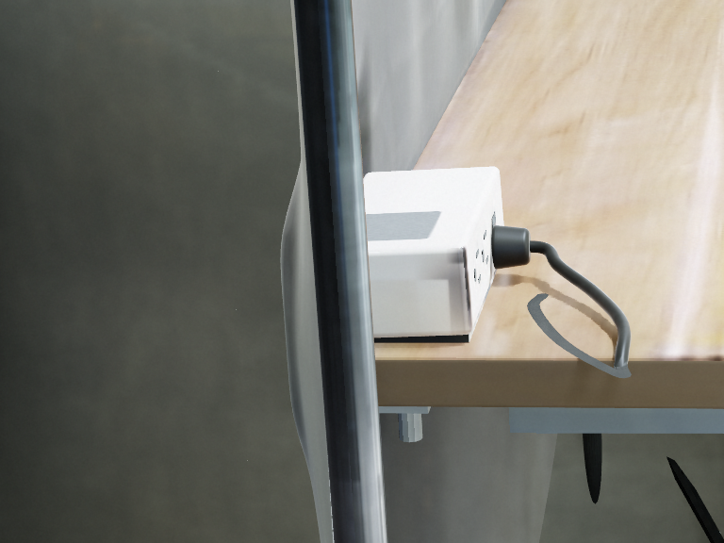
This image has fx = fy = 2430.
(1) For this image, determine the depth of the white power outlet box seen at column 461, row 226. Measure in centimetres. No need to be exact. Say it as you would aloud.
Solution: One hundred fourteen centimetres.
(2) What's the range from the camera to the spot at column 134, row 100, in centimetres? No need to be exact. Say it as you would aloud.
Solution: Two hundred sixty-nine centimetres.
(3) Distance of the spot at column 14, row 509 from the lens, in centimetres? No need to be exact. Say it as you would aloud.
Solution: Two hundred eighty-nine centimetres.
